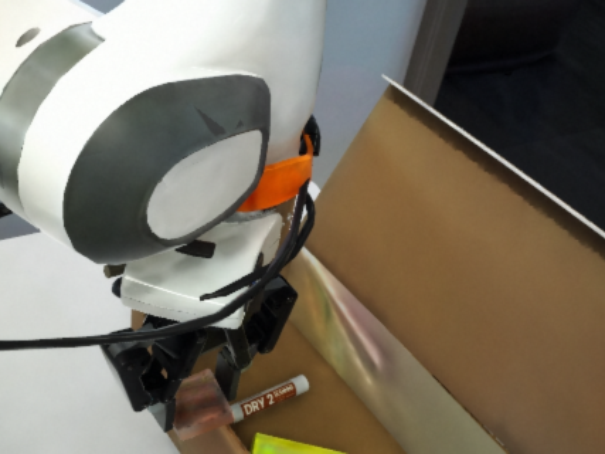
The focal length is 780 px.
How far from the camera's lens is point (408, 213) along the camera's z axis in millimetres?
730

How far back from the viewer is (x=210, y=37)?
32.0cm

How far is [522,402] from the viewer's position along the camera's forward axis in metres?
0.652

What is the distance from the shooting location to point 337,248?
77.9cm

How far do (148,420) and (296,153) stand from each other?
1.445 ft

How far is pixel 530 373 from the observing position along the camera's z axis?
0.649 metres

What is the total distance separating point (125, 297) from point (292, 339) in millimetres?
488

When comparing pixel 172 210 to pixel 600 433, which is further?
pixel 600 433

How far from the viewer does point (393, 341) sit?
0.737 metres

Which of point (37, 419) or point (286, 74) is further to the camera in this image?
point (37, 419)

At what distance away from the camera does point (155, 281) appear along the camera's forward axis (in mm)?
387

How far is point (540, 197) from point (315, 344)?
0.315 metres

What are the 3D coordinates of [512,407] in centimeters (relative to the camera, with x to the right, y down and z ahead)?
(17.7, 15.2, 65.7)

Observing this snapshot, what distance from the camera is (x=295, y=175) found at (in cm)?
40.3

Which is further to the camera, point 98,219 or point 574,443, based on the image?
point 574,443

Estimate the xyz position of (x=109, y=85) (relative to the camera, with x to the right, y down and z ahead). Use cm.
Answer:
(-7.3, -5.4, 29.5)

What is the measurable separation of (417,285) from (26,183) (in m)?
0.474
